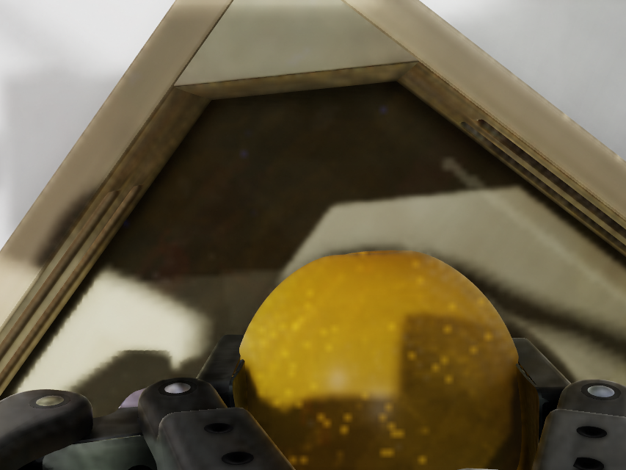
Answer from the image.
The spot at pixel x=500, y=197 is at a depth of 19.4 centimetres.
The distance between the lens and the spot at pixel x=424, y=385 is 12.8 centimetres.
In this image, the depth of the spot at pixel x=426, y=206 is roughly 19.4 centimetres.
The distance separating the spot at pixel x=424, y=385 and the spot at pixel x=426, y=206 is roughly 7.4 centimetres.
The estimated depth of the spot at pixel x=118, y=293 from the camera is 19.8 centimetres.
